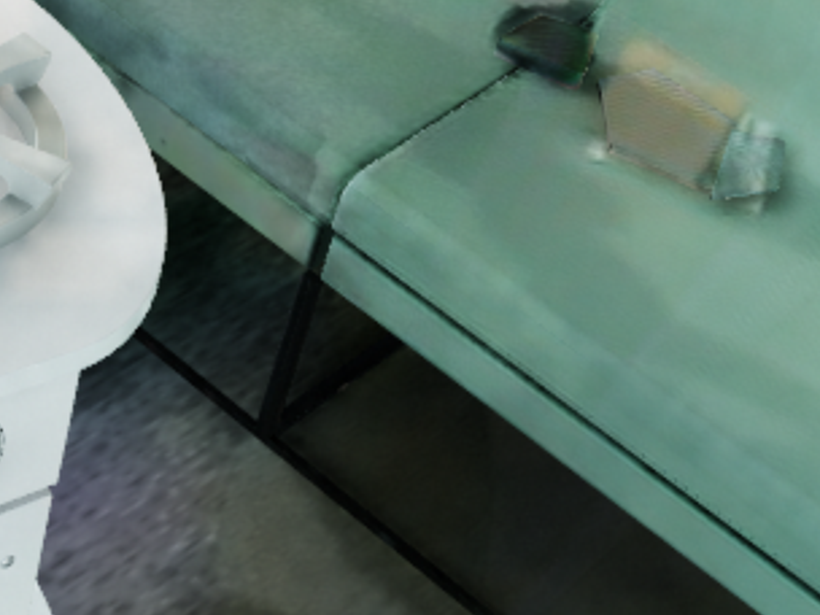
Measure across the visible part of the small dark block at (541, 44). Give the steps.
Actual size ≈ 9.5 cm
Endpoints: (509, 31), (587, 62)
Size in the image = sqrt((587 - 509)^2 + (62 - 31)^2) = 84 px
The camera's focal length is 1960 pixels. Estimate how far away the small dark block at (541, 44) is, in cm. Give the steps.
Depth = focal length * actual size / size in the image = 1960 * 9.5 / 84 = 221.7 cm
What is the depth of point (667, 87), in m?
2.266
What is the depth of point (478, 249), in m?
2.028
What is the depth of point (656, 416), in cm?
192.6
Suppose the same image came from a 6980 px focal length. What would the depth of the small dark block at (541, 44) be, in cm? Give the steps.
Depth = focal length * actual size / size in the image = 6980 * 9.5 / 84 = 789.4 cm
